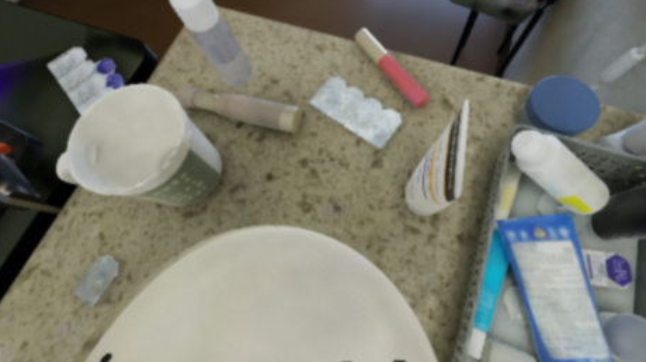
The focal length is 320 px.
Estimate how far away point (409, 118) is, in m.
0.35
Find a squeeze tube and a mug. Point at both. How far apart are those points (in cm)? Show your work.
Squeeze tube: at (556, 268), depth ~ 25.8 cm
Mug: at (135, 119), depth ~ 29.4 cm
Gap across the image ~ 37.9 cm
Depth gap = 29.4 - 25.8 = 3.6 cm
Straight-line distance = sqrt(gap across the image**2 + depth gap**2) = sqrt(37.9**2 + 3.6**2) = 38.1 cm
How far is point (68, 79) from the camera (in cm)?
38.4
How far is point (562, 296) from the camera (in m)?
0.25
